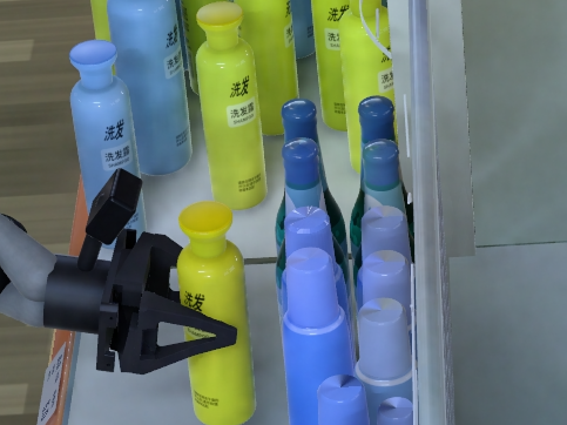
The yellow bottle @ column 216, row 283 has a depth from the camera of 2.0 meters.
By my estimate, the point at column 161, row 316 is 2.0 meters from the camera.
The camera is separated from the glass bottle @ column 302, row 190 by 2.1 meters.
The distance between the lens and the point at column 350, row 116 is 2.4 meters.
